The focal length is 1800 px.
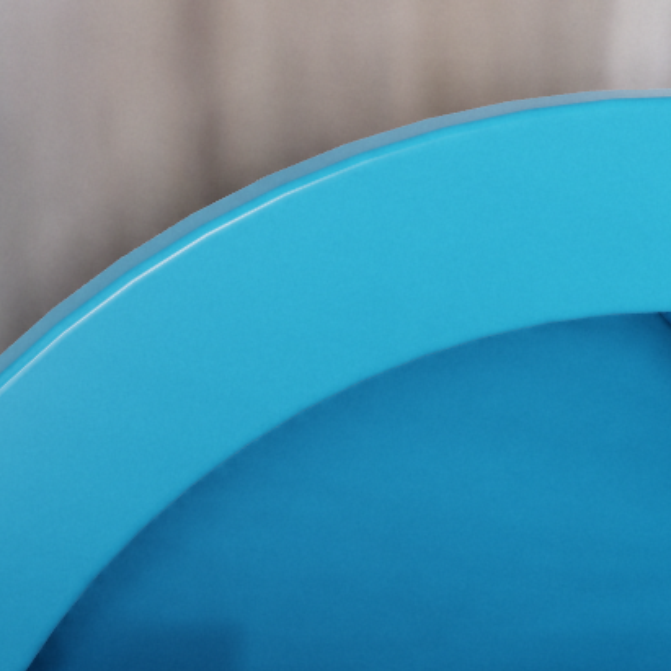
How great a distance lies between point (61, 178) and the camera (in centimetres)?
10.9

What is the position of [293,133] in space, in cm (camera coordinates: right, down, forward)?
(-0.3, -1.2, 11.1)

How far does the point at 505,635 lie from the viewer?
12.0 cm

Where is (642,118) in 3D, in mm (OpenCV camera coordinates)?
(11, -8, 70)

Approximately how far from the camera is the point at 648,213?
0.232 feet

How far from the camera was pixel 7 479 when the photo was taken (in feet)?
0.222

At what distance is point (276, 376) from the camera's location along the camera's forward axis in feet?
0.227

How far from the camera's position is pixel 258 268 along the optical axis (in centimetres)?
6.8

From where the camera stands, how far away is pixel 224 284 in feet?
0.222

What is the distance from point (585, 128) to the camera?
0.227ft

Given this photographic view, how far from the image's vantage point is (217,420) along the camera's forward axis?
69mm

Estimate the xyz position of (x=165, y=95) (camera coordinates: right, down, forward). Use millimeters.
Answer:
(-10, -15, 109)
